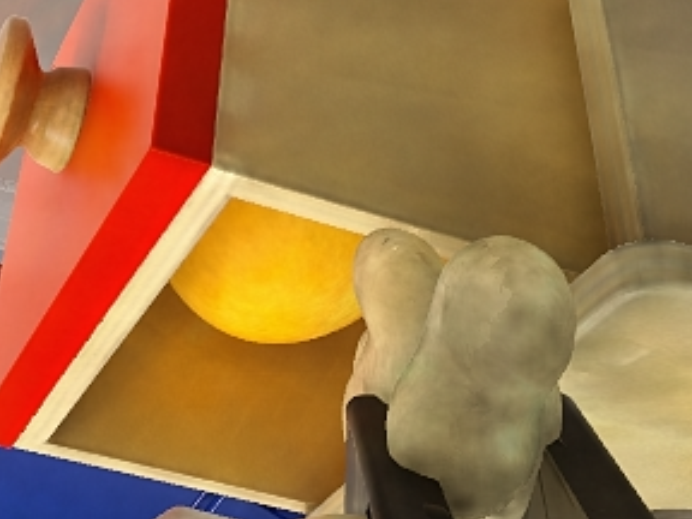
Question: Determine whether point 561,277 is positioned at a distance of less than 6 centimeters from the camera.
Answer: No

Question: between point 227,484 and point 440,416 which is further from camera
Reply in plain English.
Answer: It's point 227,484.

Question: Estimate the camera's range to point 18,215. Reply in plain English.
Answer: Looks like 30 centimeters.

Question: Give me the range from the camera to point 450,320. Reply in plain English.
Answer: Point 450,320 sits about 14 centimeters away.

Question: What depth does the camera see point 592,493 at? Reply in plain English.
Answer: I'd estimate 14 centimeters.

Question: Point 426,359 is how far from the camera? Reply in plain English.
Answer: Somewhere near 15 centimeters.

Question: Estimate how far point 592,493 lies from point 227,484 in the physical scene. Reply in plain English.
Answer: Roughly 16 centimeters.

